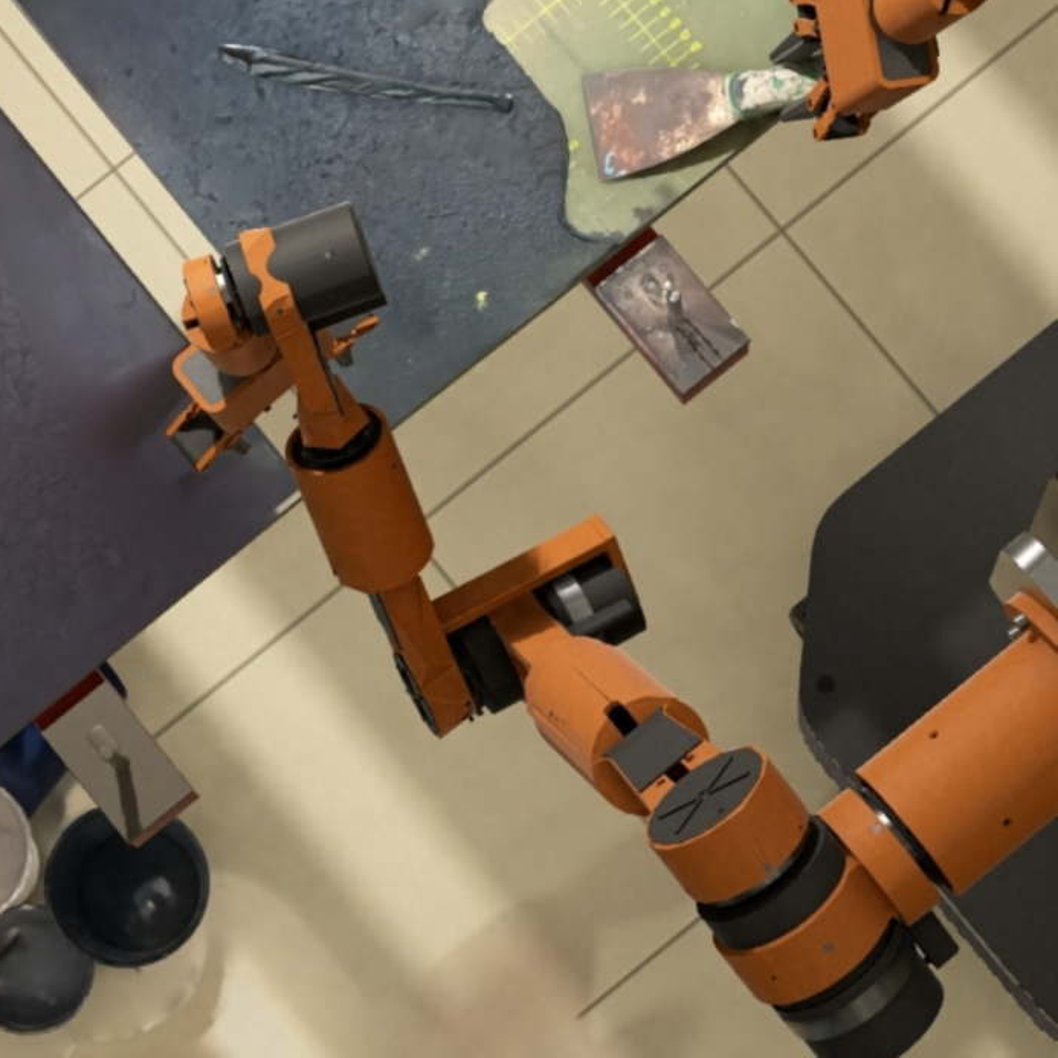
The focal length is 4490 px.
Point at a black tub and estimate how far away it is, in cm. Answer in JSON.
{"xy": [161, 906], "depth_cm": 361.8}
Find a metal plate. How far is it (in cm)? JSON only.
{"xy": [678, 342], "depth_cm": 284.1}
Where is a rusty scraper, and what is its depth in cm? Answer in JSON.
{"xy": [641, 127], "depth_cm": 284.1}
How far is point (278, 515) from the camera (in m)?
2.83
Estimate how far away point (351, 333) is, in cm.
264.8
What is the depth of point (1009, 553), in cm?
223.2
